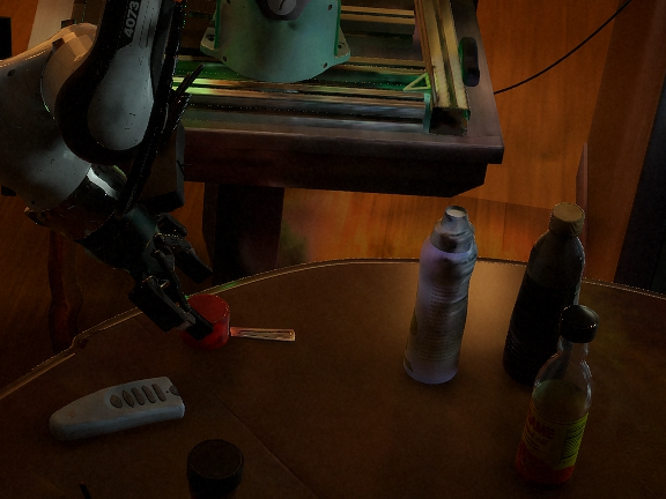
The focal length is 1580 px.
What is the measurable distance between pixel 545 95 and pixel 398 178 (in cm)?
156.9

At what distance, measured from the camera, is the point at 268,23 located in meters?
1.91

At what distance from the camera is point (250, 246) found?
6.856 ft

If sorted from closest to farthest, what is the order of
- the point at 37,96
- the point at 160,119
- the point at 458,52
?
the point at 160,119
the point at 37,96
the point at 458,52

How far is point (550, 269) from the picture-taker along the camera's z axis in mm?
1552

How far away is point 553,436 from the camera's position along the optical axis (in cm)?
147.8

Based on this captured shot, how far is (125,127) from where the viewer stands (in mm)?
1398

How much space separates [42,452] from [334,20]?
0.71 meters

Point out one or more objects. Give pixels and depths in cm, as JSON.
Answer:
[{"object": "white remote", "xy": [121, 412], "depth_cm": 152.8}, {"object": "clear glass bottle", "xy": [538, 454], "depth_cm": 149.8}, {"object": "white spray bottle", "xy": [444, 260], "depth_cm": 153.6}]

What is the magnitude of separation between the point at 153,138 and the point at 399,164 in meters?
0.66

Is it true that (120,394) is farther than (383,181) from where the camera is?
No

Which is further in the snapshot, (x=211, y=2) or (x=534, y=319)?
(x=211, y=2)

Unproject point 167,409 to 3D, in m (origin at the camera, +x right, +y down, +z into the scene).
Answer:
(-0.162, 0.157, 1.546)

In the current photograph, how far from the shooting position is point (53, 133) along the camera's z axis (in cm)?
147.9

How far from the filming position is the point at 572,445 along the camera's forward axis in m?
1.49

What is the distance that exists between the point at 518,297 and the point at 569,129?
6.078 ft

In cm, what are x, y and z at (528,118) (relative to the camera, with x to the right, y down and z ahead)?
(42.5, -28.5, 342.4)

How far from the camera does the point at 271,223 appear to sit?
206.7 cm
